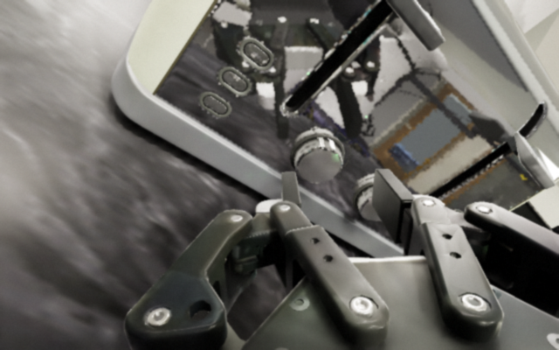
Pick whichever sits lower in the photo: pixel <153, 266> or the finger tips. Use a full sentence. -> In the photo, pixel <153, 266> appears lower than the finger tips.
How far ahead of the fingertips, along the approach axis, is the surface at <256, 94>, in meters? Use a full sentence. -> In the gripper's forward direction, the gap from the tips to the surface at <256, 94> measures 0.010 meters.
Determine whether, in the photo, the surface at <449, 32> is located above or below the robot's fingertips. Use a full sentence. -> In the photo, the surface at <449, 32> is above the robot's fingertips.
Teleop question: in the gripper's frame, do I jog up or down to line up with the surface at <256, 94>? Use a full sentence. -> For pointing at the surface at <256, 94>, the required vertical shift in the gripper frame is up.
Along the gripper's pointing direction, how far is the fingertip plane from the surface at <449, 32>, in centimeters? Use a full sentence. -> The approach depth from the fingertips to the surface at <449, 32> is about 0.7 centimeters.
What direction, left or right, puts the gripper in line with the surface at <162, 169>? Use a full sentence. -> To bring the tool in line with the surface at <162, 169>, nudge it left.
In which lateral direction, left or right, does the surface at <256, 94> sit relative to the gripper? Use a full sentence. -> The surface at <256, 94> lies to the gripper's left.
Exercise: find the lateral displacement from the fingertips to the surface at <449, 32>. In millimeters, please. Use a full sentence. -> Lining my fingers up with the surface at <449, 32> takes a sideways move of 51 millimeters to the right.
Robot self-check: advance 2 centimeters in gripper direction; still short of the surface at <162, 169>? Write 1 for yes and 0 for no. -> 0
